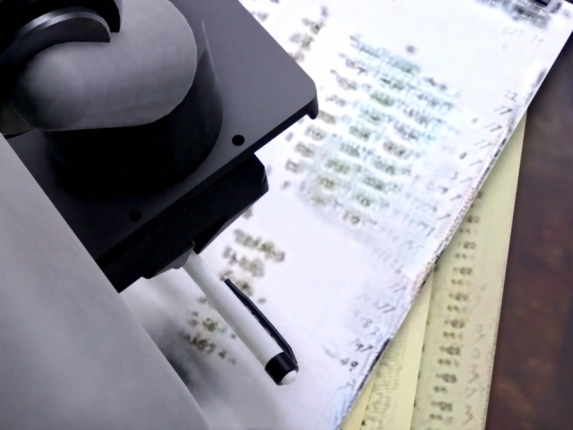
Q: Compute the depth difference, the white pen located at [196, 272] minus the surface at [157, 165]. Answer in a sentence.
A: Behind the surface at [157, 165], at a greater camera distance, sits the white pen located at [196, 272], by 4.3 inches.
Q: What's the depth of the surface at [503, 360] in this frame? Answer in a sentence.
A: The camera is separated from the surface at [503, 360] by 26.0 inches.
Q: Which is further off, the surface at [23, 236] or the surface at [442, 268]? Answer in a sentence.
A: Ranking the surface at [23, 236] and the surface at [442, 268] by depth, the farther comes out as the surface at [442, 268].
Q: How far into the scene is the surface at [492, 337], counting from the camera? Answer in a sentence.
A: From the viewpoint of this photo, the surface at [492, 337] is 26.1 inches away.
Q: Would you say the surface at [132, 32] lies more than 40 inches from where the camera is? Answer yes or no.
A: no
